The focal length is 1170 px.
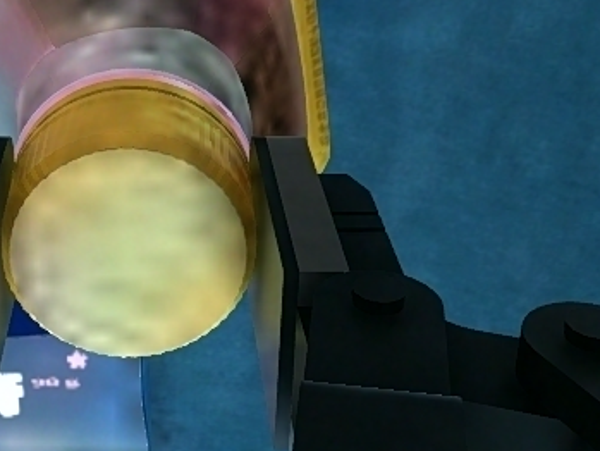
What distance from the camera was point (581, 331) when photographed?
10.6cm

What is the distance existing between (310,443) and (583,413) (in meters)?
0.029

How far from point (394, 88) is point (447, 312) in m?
0.094

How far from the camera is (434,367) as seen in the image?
10.2cm

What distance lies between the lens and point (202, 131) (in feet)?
0.461

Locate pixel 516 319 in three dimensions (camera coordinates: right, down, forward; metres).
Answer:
(0.080, 0.034, 0.453)

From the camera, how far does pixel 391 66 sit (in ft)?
1.307

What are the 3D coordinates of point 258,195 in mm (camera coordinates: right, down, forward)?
(-5, -4, 140)

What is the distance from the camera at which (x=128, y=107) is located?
0.139 meters

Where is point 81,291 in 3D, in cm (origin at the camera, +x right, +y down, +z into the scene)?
(-2.6, 0.8, 14.0)

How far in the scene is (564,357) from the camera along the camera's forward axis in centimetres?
10.5

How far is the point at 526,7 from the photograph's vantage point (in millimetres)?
394

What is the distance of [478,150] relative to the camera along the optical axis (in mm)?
417

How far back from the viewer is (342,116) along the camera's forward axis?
405 millimetres
